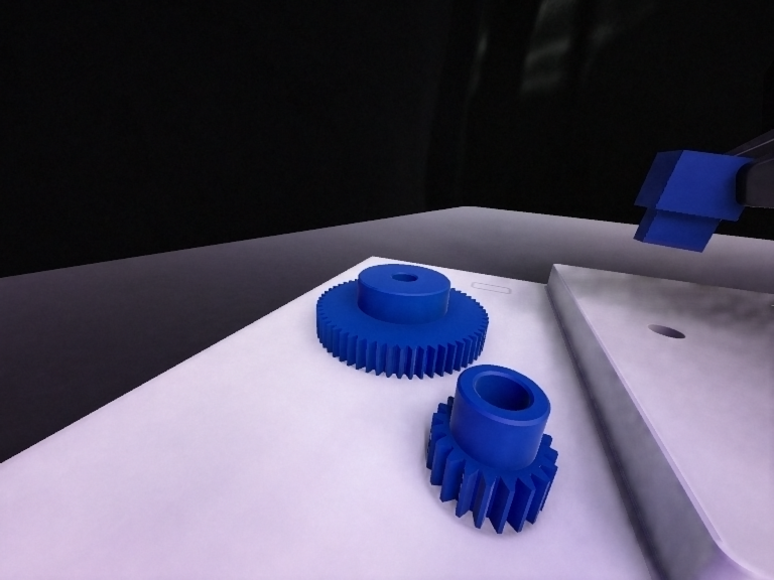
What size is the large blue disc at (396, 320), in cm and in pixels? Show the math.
True size: about 5.6 cm
Edge pixels: (316, 312), (486, 329)
Size in the image = sqrt((486 - 316)^2 + (329 - 312)^2) = 171 px
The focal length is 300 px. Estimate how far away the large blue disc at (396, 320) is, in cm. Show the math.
Depth = focal length * true size / size in the image = 300 * 5.6 / 171 = 9.8 cm
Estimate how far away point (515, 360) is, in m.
0.097
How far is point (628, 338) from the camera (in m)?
0.088
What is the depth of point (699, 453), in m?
0.050
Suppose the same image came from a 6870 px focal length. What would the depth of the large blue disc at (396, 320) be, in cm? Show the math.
Depth = focal length * true size / size in the image = 6870 * 5.6 / 171 = 225.0 cm
